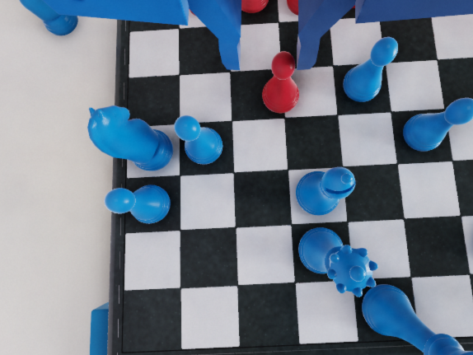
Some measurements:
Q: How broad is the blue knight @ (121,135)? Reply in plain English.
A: Roughly 0.015 metres.
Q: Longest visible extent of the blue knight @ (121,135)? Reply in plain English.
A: Around 0.030 metres, longest side.
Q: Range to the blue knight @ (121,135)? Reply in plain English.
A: 0.066 metres.
